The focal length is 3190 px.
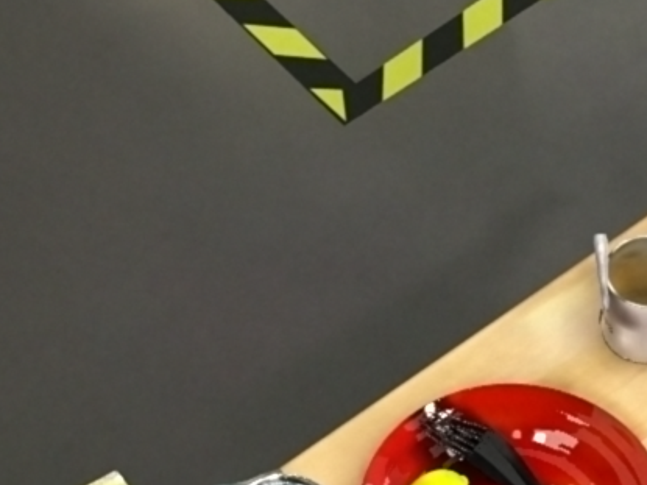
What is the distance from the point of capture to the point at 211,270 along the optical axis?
4097mm

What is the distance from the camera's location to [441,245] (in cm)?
411.5

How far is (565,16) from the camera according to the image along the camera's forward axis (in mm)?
4340

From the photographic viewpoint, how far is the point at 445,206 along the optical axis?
4152 millimetres

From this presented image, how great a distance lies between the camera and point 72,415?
156.21 inches

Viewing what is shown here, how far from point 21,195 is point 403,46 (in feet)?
1.837

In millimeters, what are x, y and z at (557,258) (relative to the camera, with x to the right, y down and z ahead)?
(299, 20, 4100)

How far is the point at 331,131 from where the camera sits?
422.9cm

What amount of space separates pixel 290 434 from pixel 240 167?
424 millimetres

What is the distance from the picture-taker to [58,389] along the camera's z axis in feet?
13.096

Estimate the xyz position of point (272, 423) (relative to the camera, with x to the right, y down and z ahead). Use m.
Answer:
(-0.064, 0.224, 3.956)

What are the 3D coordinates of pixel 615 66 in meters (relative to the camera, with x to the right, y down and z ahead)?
(0.389, -0.235, 4.287)

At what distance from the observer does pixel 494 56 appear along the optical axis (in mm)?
4300

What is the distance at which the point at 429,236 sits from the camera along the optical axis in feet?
13.530
